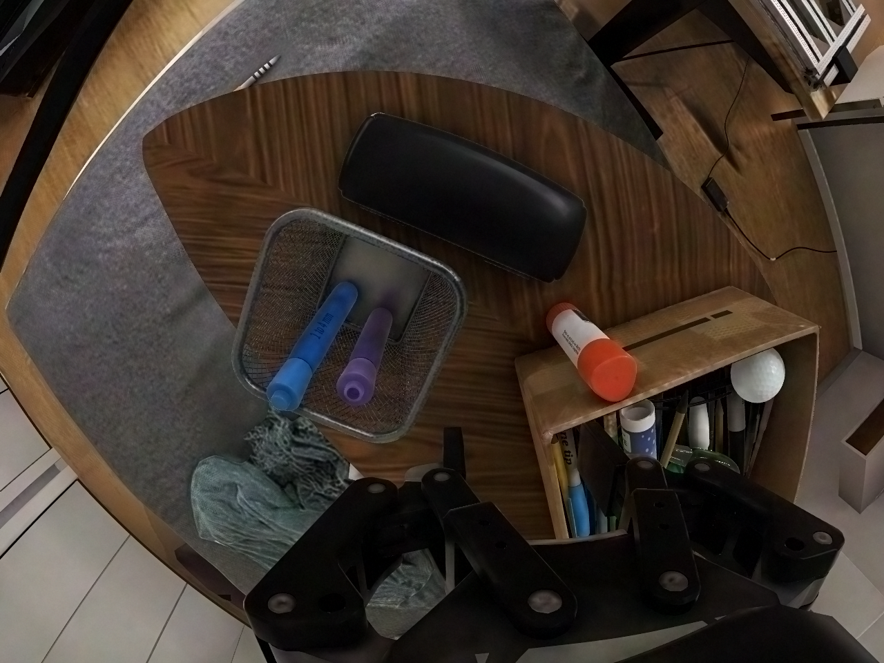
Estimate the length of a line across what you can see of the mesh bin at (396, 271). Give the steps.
Actual size ≈ 10.1 cm
Edge pixels: (248, 286), (442, 367)
Apparent size = √((442 − 248)² + (367 − 286)²) = 210 px
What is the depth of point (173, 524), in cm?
90.3
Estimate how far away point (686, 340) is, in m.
0.242
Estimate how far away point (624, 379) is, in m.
0.206
